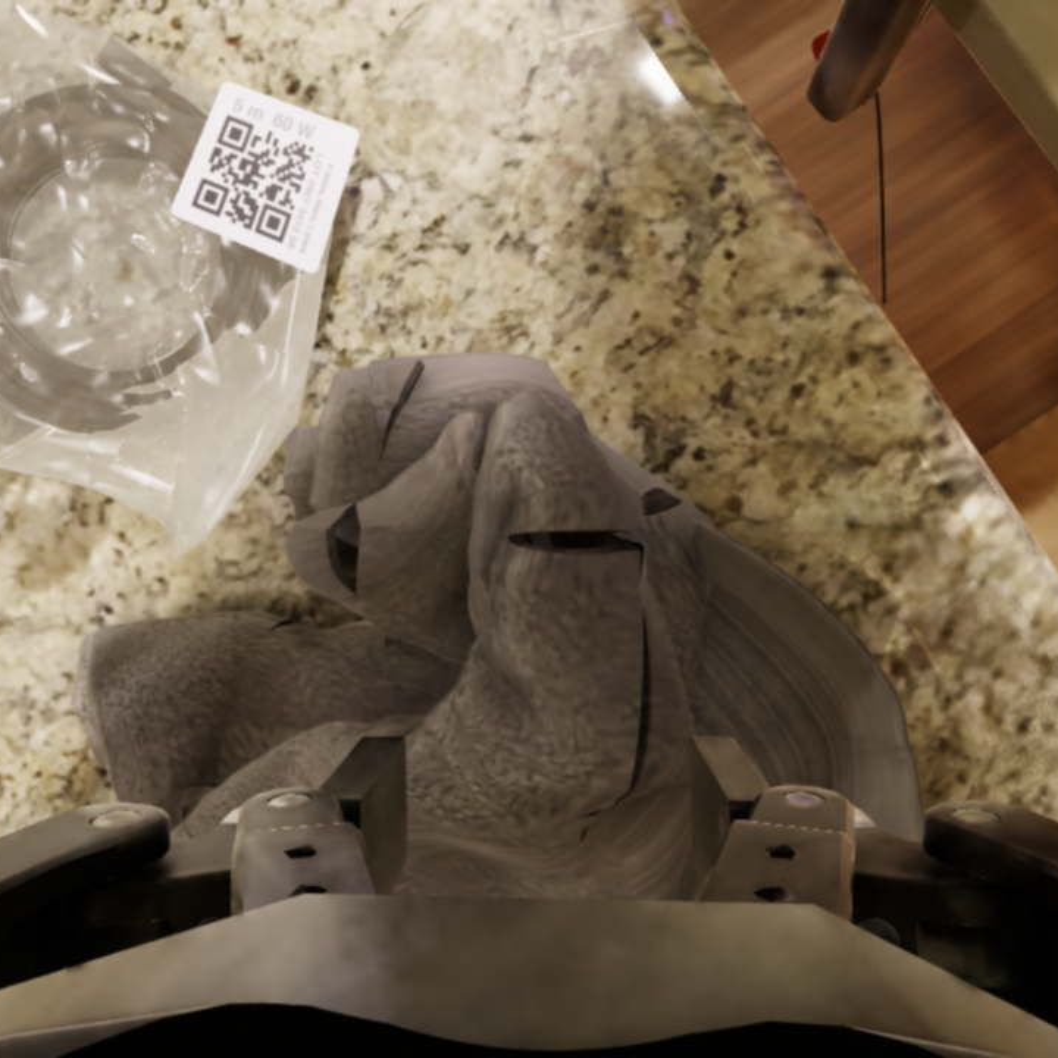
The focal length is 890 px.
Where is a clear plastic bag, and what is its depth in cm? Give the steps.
Pixel: (131, 213)
Edge pixels: (34, 475), (170, 70)
Size in pixels = √((170 − 34)² + (475 − 70)²) = 427 px
True size ≈ 15.3 cm
Depth = focal length × true size ÷ size in pixels = 890 × 15.3 ÷ 427 = 31.9 cm
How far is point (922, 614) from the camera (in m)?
0.331
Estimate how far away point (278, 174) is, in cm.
31.0
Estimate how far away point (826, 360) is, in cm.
33.1
